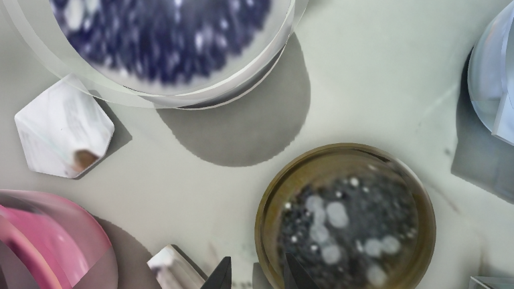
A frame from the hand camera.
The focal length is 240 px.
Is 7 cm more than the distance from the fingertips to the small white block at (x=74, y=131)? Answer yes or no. no
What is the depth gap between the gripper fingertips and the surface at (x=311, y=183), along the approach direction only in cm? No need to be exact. 4 cm along the approach axis.
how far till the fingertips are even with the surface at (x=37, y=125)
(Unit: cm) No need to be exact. That'd be 5 cm.
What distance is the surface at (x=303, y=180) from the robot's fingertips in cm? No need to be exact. My estimate: 6 cm.
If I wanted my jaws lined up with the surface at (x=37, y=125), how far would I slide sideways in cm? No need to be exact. Looks like 14 cm left.
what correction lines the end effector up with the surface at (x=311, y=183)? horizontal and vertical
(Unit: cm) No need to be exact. Translate 3 cm right and 2 cm up.
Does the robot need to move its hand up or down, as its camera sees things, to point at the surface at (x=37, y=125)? Up in the wrist-cam view.
